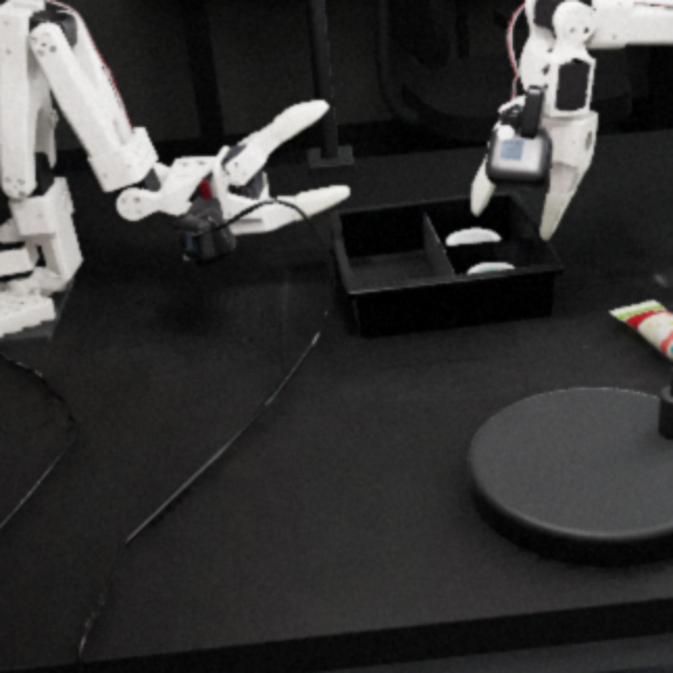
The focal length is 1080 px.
1. Looking at this photo, what's the depth of the black tray at (x=399, y=278)? Round it.
Approximately 93 cm.
2. How much distance separates the camera from point (x=130, y=226)? Round it.
111 cm or so.
3. Could you estimate how far the desk lamp at (x=526, y=471) is from the camera? Round it.
64 cm.
4. Please determine how far apart the desk lamp at (x=526, y=471) and the black tray at (x=399, y=278) are. Round it.
Close to 33 cm.
5. What depth does the camera see point (x=405, y=94) at? Round it.
Around 248 cm.
6. Estimate the real-world distance between point (x=607, y=78) and point (x=113, y=632). Round it.
~206 cm
7. depth from camera for point (x=582, y=405)
Round it.
It's roughly 70 cm from the lens.
